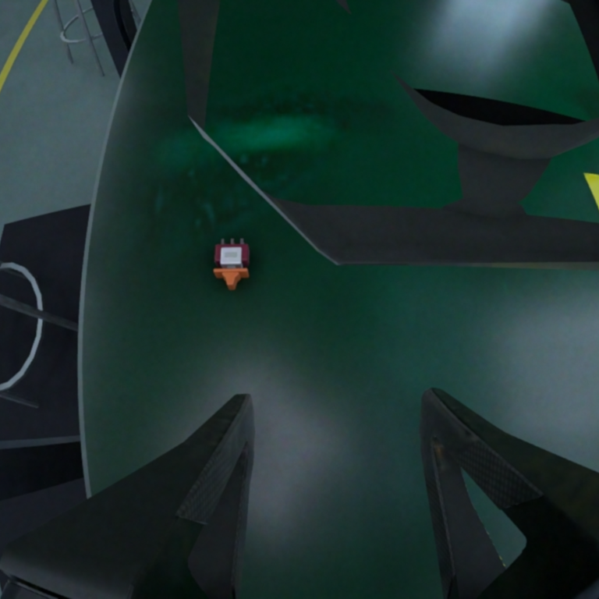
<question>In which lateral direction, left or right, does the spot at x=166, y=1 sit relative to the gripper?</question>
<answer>Left, judging by the image.</answer>
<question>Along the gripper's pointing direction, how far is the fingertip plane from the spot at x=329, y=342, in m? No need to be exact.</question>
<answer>Approx. 0.06 m.</answer>
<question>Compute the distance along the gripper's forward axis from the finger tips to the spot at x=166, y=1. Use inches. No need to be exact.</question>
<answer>Looks like 10 in.</answer>
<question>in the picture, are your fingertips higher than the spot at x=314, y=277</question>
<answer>No.</answer>
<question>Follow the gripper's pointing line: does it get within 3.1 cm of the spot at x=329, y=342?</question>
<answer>yes</answer>
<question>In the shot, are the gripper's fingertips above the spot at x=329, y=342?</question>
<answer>No.</answer>
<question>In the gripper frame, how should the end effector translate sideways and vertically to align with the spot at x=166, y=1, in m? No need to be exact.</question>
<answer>It's 0.13 m left and 0.21 m up in the gripper's frame.</answer>
